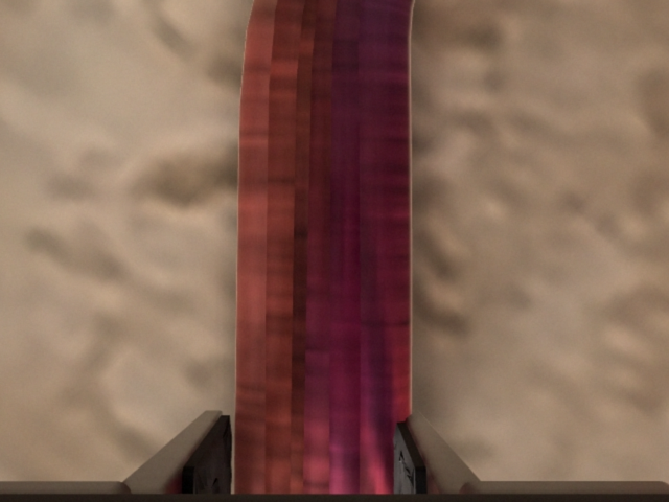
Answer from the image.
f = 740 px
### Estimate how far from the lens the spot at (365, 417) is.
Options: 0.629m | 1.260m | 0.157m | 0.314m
0.157m

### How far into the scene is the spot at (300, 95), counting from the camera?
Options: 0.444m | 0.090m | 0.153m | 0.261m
0.153m

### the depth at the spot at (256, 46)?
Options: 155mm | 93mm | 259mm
155mm

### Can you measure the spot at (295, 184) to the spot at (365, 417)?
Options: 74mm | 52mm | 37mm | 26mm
52mm

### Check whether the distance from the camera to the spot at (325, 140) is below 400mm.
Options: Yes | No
Yes

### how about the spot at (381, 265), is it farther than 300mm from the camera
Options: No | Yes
No

